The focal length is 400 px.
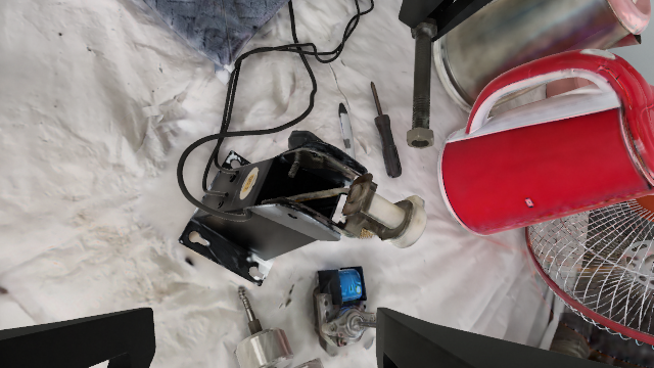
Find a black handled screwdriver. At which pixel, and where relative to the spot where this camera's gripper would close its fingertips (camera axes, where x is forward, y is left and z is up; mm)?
[386, 141], offset (412, -96, 98)

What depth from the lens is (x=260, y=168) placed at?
0.334m

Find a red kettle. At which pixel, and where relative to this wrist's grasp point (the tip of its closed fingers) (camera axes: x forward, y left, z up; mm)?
(608,145), offset (311, -316, 83)

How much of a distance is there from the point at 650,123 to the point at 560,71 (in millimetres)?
103

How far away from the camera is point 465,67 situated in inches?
24.29

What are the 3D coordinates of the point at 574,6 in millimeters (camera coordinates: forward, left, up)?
(498, -305, 218)

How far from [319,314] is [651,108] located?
1.333 ft

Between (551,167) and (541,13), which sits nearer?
(551,167)

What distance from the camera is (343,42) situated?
0.529m

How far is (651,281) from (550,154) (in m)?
0.322

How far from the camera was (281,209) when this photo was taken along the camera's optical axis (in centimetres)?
27.0

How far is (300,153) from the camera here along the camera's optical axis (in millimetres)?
298

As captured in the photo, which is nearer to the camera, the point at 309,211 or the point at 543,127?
the point at 309,211

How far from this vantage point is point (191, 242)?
376mm

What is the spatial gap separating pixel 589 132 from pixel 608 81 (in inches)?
2.17

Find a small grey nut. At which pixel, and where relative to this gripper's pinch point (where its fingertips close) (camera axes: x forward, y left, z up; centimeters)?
[428,134], offset (5.6, -6.1, 6.3)

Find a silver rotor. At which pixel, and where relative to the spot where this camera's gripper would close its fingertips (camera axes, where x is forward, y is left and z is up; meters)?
[279, 351], offset (0.231, 0.023, -0.102)

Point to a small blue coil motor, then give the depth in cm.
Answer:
[343,316], 41.5 cm

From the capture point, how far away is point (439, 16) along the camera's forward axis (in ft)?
0.659

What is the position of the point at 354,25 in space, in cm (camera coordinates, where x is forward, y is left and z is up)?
(55.7, -3.7, 21.9)

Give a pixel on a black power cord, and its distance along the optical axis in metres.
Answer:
[215, 212], 0.330 metres

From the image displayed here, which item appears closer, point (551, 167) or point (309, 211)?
point (309, 211)

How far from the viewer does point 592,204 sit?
0.479 metres
